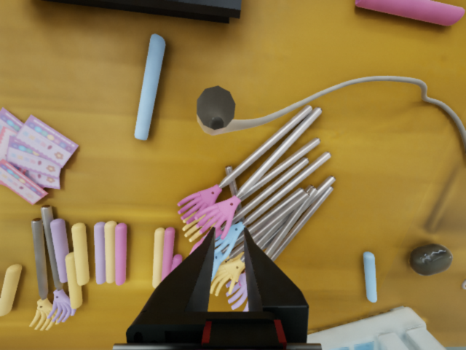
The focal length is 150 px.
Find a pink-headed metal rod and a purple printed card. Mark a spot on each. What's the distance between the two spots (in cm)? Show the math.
Pink-headed metal rod: pixel (211, 196), depth: about 18.8 cm
Purple printed card: pixel (36, 140), depth: about 17.4 cm
Difference in the image plane: about 20.6 cm
Depth difference = 18.8 - 17.4 = 1.4 cm
Total distance = sqrt(difference in the image plane^2 + depth difference^2) = sqrt(20.6^2 + 1.4^2) = 20.6 cm
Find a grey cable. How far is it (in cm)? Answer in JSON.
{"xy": [211, 98], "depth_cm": 1.9}
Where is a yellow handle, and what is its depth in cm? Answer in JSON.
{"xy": [76, 290], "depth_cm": 23.4}
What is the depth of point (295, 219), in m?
0.197
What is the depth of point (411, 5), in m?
0.146
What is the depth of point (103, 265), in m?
0.222
